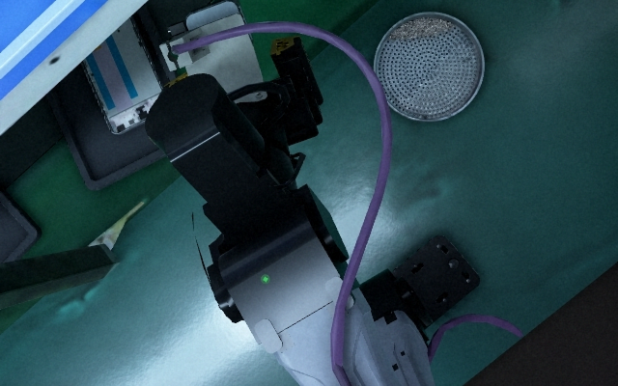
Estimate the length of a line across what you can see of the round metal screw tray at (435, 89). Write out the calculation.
Real size: about 11.8 cm
Edges: (409, 15), (451, 116)
Size in the image = sqrt((451 - 409)^2 + (116 - 15)^2) = 109 px
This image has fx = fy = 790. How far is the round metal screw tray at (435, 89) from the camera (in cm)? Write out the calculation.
Depth = focal length * real size / size in the image = 790 * 11.8 / 109 = 85.5 cm
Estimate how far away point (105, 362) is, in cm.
91.8
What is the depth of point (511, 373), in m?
1.104
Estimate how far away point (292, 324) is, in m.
0.483
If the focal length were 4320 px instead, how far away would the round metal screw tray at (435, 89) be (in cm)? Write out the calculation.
Depth = focal length * real size / size in the image = 4320 * 11.8 / 109 = 467.7 cm
